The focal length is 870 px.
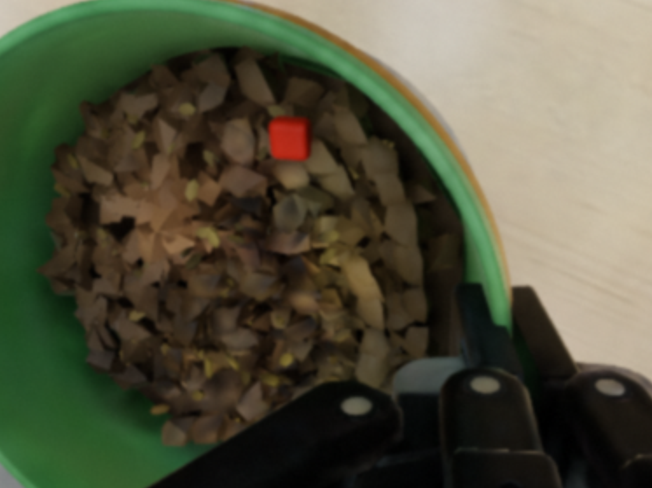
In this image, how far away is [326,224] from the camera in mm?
179

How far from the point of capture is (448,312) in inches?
7.24

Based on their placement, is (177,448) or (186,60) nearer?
(186,60)

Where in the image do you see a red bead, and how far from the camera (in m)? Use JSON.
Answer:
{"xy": [285, 146], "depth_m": 0.170}

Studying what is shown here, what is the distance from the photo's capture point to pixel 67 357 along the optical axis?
0.207 metres

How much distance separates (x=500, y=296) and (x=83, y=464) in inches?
4.30

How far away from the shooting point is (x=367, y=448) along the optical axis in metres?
0.107

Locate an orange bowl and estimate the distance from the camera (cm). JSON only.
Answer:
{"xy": [284, 14], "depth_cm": 14.4}

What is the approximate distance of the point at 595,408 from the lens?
113 mm

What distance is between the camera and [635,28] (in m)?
0.263

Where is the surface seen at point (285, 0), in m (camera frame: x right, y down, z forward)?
(-0.013, -0.078, 0.288)

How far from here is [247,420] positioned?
0.202 m

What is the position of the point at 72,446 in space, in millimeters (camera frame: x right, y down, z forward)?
(-58, 46, 198)

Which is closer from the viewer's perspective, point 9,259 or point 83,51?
point 83,51

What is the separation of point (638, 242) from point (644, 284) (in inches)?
0.60

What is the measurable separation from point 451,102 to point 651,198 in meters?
0.071

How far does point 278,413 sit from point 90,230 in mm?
102

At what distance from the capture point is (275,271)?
0.606ft

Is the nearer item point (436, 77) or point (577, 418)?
point (577, 418)
